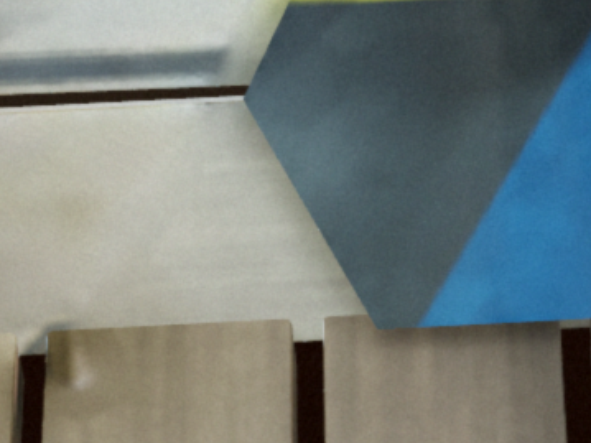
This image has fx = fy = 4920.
What distance separates the spot at pixel (545, 178) from the camera in m? Just the number. 1.117
How far off is the spot at pixel (425, 293) from whoever took this picture in m? Just the number. 1.120
What's the camera depth reading for the spot at pixel (529, 282) in m? Just the number. 1.119
Along the viewing direction, how far away is the spot at pixel (427, 130) in m? Just the number. 1.117
